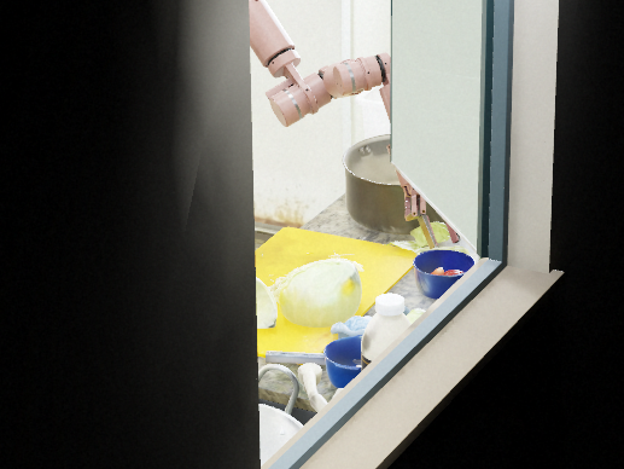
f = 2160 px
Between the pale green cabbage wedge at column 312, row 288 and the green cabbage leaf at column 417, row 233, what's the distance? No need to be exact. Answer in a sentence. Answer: In the real scene, the pale green cabbage wedge at column 312, row 288 and the green cabbage leaf at column 417, row 233 are separated by 0.4 m, point to point.
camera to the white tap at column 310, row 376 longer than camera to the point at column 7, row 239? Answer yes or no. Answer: yes
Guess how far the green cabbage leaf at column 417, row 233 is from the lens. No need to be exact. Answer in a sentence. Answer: The green cabbage leaf at column 417, row 233 is at a depth of 4.0 m.
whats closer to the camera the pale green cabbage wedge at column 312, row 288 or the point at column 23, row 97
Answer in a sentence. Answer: Comparing how far the pale green cabbage wedge at column 312, row 288 and the point at column 23, row 97 are from the camera, the nearer is the point at column 23, row 97.
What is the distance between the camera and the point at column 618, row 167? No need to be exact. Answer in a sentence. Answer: The camera depth at the point at column 618, row 167 is 3.6 m.
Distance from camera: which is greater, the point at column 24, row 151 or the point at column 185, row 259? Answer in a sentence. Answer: In this photo, of the point at column 24, row 151 and the point at column 185, row 259, the more distant one is the point at column 185, row 259.
